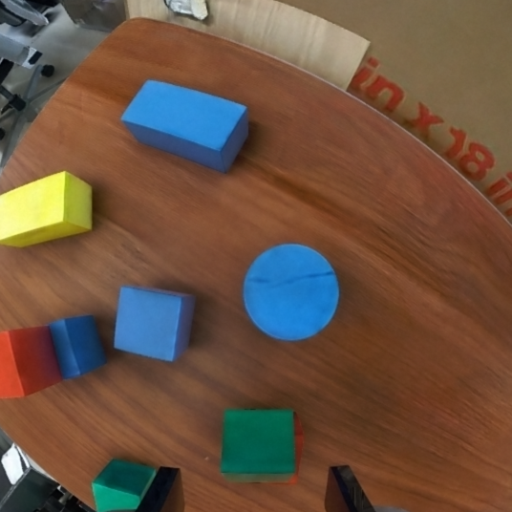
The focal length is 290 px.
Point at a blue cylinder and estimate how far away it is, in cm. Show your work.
Position in the image: (304, 285)
Opposite edges: (257, 258), (325, 326)
Size in the image = √((325 − 257)² + (326 − 258)²) = 96 px
Actual size ≈ 2.9 cm
Depth = focal length × actual size ÷ size in the image = 290 × 2.9 ÷ 96 = 8.8 cm
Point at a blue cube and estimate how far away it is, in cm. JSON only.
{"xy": [142, 326], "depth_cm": 12.0}
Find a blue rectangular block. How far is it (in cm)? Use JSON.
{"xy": [173, 119], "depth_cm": 12.4}
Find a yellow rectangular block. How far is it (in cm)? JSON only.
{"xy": [59, 209], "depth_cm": 12.2}
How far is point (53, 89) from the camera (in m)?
0.796
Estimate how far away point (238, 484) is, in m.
0.145
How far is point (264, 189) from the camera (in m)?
0.151
